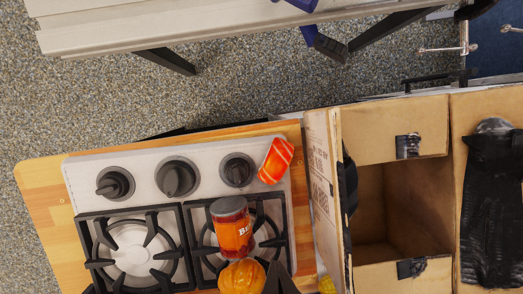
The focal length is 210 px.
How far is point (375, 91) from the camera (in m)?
0.82
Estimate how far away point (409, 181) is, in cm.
24.9
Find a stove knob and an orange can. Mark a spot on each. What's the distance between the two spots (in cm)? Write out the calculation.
Stove knob: pixel (180, 182), depth ≈ 26.7 cm
Orange can: pixel (231, 238), depth ≈ 23.7 cm
Offset across the image ≈ 9.0 cm
Depth offset = 26.7 - 23.7 = 3.0 cm
Distance = √(offset across the image² + depth offset²) = √(9.0² + 3.0²) = 9.5 cm
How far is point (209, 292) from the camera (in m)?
0.33
